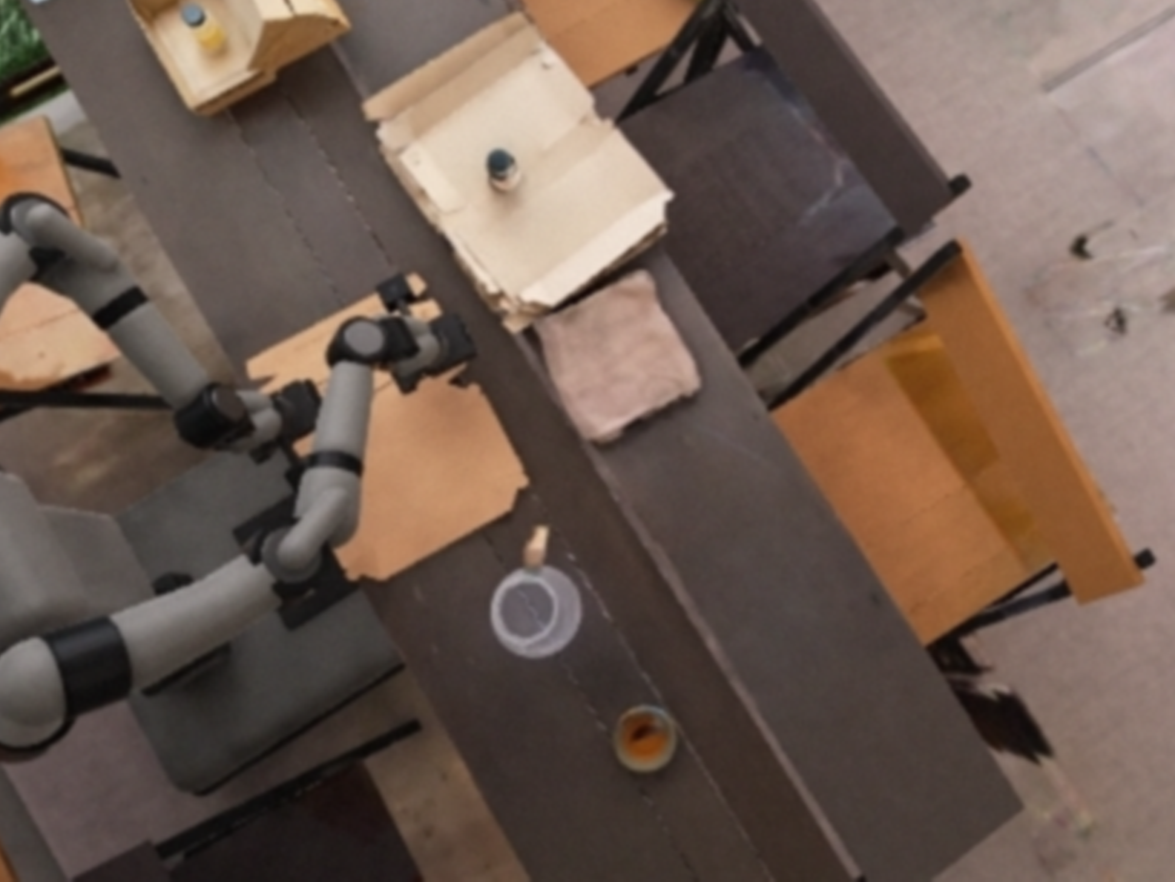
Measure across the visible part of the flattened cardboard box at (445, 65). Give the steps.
Physical size ≈ 22.7 cm
Edges: (386, 117), (505, 14)
Apparent size = √((505 - 386)² + (117 - 14)²) = 157 px
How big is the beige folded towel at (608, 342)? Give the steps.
Physical size ≈ 18.9 cm
Edges: (586, 298), (646, 419)
Apparent size = √((646 - 586)² + (419 - 298)²) = 135 px
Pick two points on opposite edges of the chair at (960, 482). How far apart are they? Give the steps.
Physical size ≈ 48.2 cm
Edges: (862, 318), (1036, 609)
Apparent size = √((1036 - 862)² + (609 - 318)²) = 339 px
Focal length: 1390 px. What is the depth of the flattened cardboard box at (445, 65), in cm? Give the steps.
Distance = focal length × physical size / apparent size = 1390 × 22.7 / 157 = 201.0 cm
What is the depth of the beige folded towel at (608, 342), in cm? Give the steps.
Distance = focal length × physical size / apparent size = 1390 × 18.9 / 135 = 194.6 cm
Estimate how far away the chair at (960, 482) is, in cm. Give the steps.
Distance = focal length × physical size / apparent size = 1390 × 48.2 / 339 = 197.6 cm
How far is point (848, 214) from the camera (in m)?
2.27
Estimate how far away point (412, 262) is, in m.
1.97
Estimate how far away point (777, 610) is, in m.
1.89
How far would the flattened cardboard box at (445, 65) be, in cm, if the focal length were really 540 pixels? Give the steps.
Distance = focal length × physical size / apparent size = 540 × 22.7 / 157 = 78.1 cm
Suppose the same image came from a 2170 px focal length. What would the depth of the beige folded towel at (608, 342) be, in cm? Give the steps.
Distance = focal length × physical size / apparent size = 2170 × 18.9 / 135 = 303.8 cm
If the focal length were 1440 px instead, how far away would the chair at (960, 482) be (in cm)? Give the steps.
Distance = focal length × physical size / apparent size = 1440 × 48.2 / 339 = 204.7 cm
